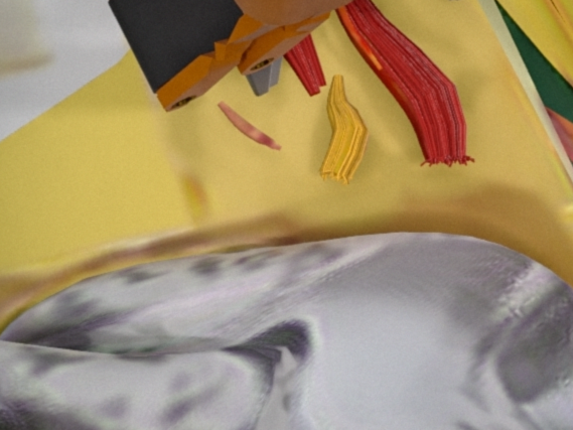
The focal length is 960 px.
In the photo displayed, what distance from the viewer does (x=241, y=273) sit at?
0.256 metres

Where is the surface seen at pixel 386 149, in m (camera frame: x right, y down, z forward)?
(0.031, -0.020, 0.291)

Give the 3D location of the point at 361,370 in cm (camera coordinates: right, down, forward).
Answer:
(1.9, 3.9, 23.9)

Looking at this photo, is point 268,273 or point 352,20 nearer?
point 268,273

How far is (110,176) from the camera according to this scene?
296 millimetres

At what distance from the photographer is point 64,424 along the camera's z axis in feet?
0.767

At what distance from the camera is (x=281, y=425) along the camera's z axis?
0.241 metres

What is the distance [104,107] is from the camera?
1.001ft

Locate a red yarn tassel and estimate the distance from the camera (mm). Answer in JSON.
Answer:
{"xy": [438, 118], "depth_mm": 284}

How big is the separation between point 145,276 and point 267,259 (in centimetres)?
3.8

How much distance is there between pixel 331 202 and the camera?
287 millimetres

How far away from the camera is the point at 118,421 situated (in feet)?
0.772

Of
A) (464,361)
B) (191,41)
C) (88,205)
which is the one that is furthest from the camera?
(88,205)

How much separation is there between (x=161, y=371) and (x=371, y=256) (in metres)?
0.060

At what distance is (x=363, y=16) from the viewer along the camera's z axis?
302mm

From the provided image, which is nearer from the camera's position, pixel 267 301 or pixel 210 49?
pixel 210 49

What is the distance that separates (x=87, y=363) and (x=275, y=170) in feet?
0.277

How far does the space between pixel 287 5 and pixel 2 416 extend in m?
0.137
